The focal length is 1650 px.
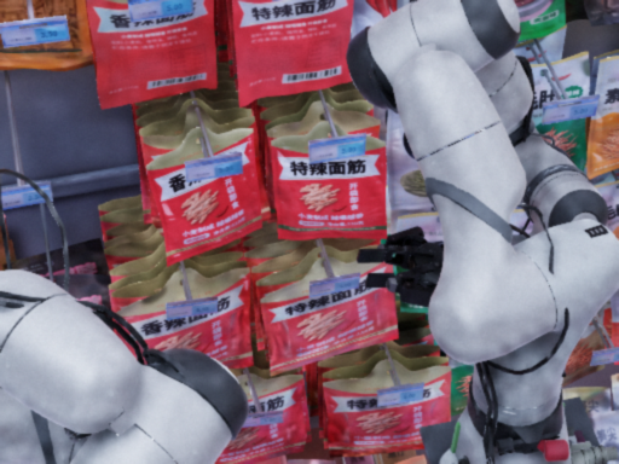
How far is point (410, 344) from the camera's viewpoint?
302.2 cm

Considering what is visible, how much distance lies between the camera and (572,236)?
1920 mm

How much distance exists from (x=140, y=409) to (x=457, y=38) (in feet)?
2.151

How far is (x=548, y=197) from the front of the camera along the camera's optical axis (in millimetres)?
2245

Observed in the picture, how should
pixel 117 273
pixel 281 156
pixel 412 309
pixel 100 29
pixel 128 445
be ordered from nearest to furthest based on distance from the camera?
pixel 128 445
pixel 100 29
pixel 281 156
pixel 117 273
pixel 412 309

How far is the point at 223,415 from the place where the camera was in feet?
5.145

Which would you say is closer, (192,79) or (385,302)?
(192,79)

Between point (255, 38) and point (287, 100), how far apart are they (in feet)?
0.745

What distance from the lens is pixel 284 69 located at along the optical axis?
2.375 m

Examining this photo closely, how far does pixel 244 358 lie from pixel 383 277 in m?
0.651

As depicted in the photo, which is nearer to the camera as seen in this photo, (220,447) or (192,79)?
(220,447)

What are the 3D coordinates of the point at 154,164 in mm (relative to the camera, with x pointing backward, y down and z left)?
(-2420, -99, 228)

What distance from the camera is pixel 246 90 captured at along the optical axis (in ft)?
7.844

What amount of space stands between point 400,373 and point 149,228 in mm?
531

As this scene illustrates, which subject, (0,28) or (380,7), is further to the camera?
(380,7)

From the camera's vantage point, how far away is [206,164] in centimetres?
234.7

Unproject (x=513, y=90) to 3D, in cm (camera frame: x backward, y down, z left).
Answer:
(-210.4, -18.2, -26.0)

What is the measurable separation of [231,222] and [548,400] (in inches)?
27.82

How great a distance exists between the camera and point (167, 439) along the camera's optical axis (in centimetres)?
154.1

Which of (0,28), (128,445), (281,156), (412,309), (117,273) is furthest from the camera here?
(412,309)

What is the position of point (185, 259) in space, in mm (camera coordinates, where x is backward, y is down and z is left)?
(-2649, 44, 199)

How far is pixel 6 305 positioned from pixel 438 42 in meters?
0.674

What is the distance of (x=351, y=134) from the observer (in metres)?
2.370
